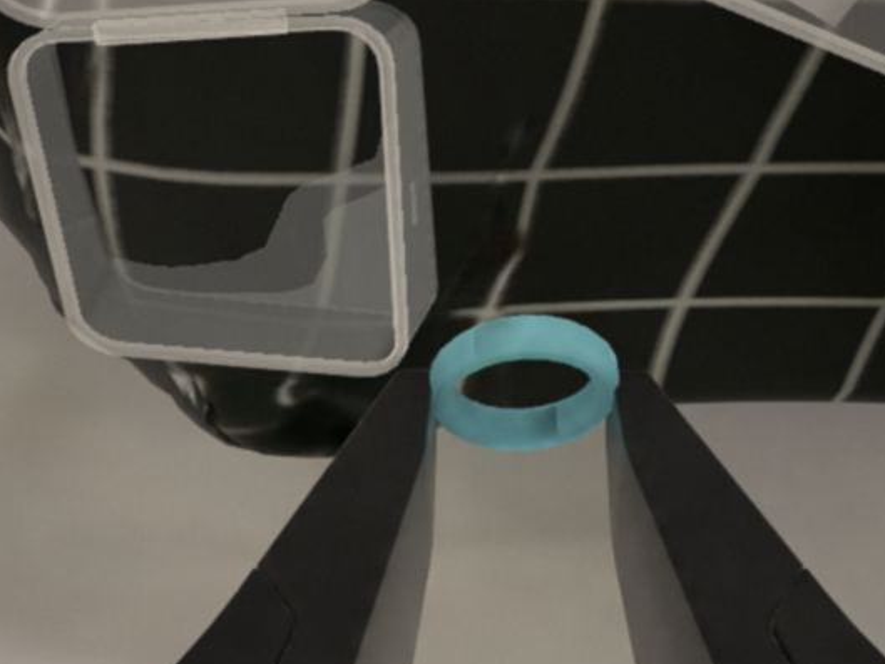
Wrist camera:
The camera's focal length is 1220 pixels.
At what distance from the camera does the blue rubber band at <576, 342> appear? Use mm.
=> 124 mm
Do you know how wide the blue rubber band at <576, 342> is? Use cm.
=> 1.9 cm
